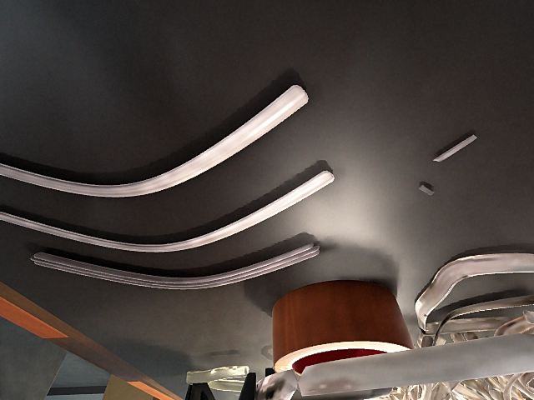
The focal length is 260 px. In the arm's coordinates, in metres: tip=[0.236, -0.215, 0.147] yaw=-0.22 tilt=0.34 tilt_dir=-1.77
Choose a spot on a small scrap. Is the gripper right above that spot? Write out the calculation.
Small scrap: at (454, 149)
Spot straight below the gripper: (261, 239)
Error right in the picture ≈ 0.083 m
Error up in the picture ≈ 0.064 m
Picture right, in the arm's axes = (cos(yaw), sin(yaw)) = (cos(-0.22), sin(-0.22)) = (0.976, -0.218)
Picture up, in the arm's axes = (-sin(yaw), cos(yaw)) = (0.218, 0.976)
Move = error right × picture right + error up × picture up = 0.083 × (0.976, -0.218) + 0.064 × (0.218, 0.976) = (0.095, 0.044) m
Target = tip + move = (0.236, -0.215) + (0.095, 0.044) = (0.331, -0.171) m
Length of the move = √(0.095² + 0.044²) = 0.105 m
Lined up (within 0.02 m)? 0.105 ≥ 0.02, so no
